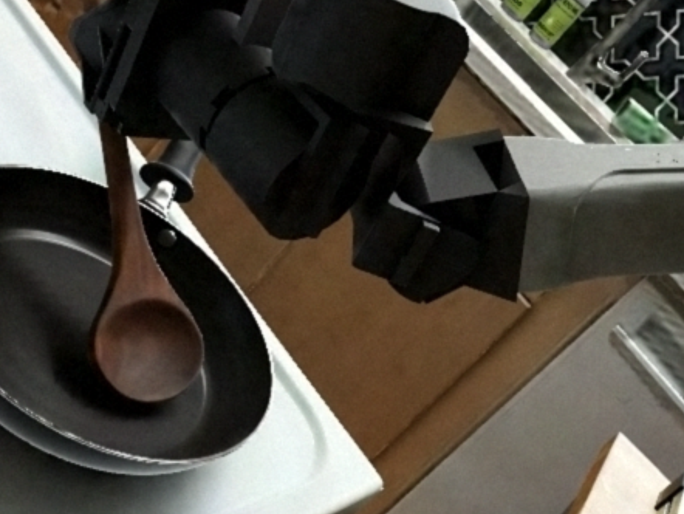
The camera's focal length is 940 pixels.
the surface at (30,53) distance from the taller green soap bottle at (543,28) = 1672 mm
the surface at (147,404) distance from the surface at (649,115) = 1831 mm
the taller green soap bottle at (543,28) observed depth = 2186 mm
